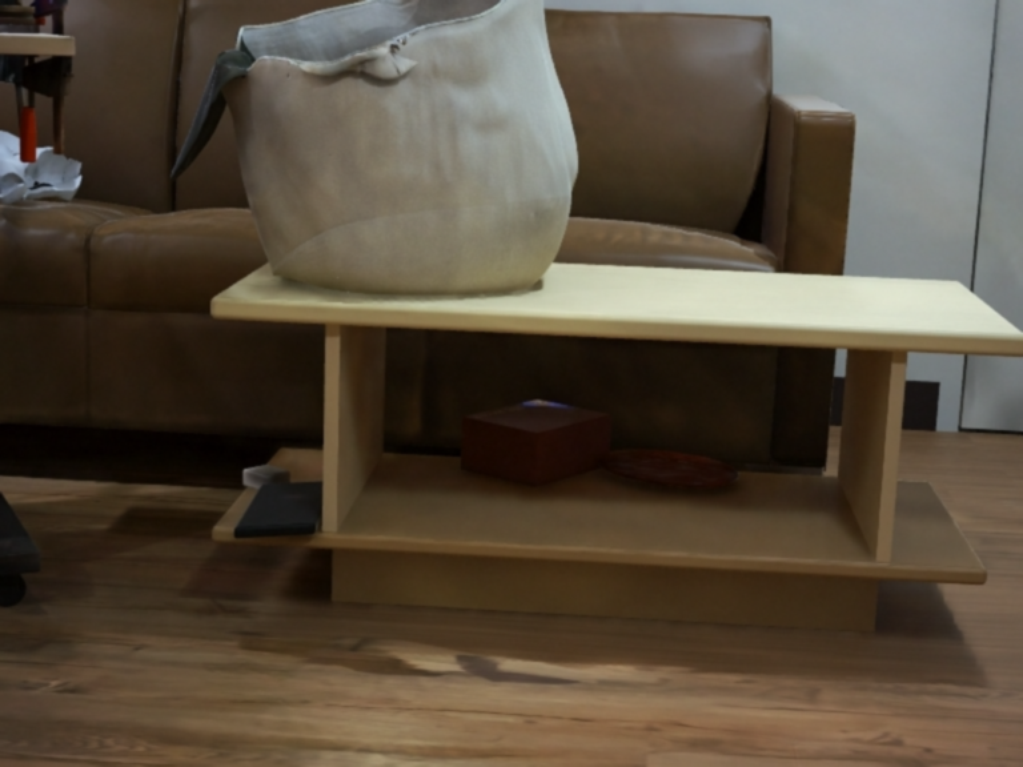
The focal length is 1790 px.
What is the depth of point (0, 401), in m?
3.089
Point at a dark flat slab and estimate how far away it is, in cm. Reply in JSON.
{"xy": [285, 506], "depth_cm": 247.5}
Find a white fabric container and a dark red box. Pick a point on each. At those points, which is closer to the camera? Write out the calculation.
White fabric container: pixel (376, 196), depth ≈ 233.0 cm
Dark red box: pixel (526, 454), depth ≈ 269.2 cm
Compare the depths: 233.0 < 269.2
Closer: white fabric container
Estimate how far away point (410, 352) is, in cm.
301.4
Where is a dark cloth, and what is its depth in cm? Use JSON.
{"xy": [204, 127], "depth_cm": 246.9}
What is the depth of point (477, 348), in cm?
300.4
